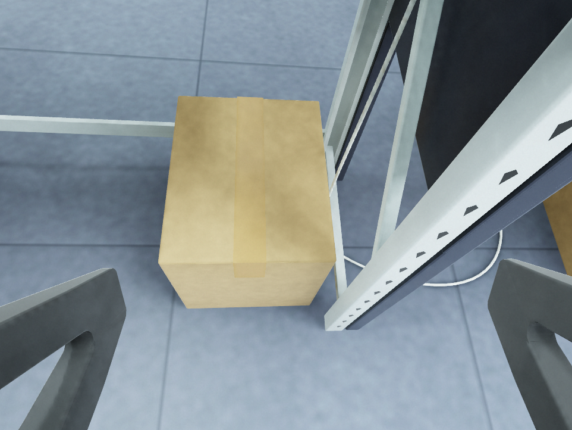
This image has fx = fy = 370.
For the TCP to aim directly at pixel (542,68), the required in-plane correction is one hundred thirty-four millimetres right and thirty-three millimetres up.
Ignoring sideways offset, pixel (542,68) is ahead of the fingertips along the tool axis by one hundred forty-seven millimetres.
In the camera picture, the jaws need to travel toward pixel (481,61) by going up.
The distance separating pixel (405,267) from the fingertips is three hundred sixty-three millimetres.
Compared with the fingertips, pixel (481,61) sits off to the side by one hundred sixty-three millimetres right.
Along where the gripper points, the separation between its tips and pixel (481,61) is two hundred eighty-three millimetres.
